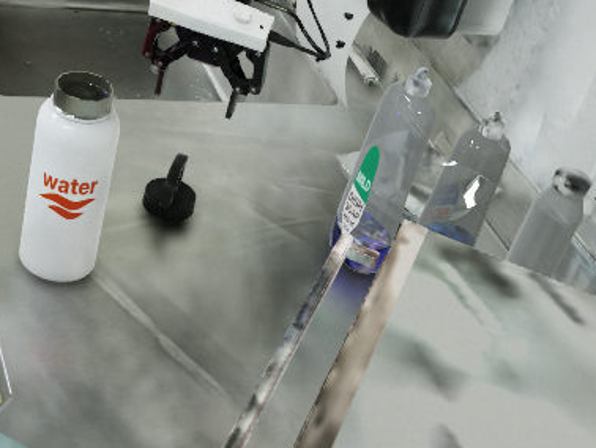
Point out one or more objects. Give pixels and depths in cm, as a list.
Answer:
- white water bottle [79, 194]: 123.3 cm
- clear soap bottle [475, 174]: 138.8 cm

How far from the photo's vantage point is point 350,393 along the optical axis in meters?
0.789

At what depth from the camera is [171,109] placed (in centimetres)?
168.5

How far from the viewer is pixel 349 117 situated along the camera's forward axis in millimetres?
1804

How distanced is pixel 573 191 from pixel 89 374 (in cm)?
59.0

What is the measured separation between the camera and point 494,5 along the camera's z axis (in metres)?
1.608

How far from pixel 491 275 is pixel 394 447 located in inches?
9.55

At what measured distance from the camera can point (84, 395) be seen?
1.169 meters

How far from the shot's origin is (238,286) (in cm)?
138.7

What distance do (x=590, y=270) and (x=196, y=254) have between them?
0.496 m

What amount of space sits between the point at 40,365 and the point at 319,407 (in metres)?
0.510

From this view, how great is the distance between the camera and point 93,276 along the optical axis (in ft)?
4.360

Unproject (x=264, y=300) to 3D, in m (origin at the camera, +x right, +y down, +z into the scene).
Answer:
(-0.041, 0.093, 1.378)

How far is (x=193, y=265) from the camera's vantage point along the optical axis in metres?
1.396

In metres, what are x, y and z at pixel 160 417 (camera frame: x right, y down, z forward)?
(-0.145, 0.203, 1.173)
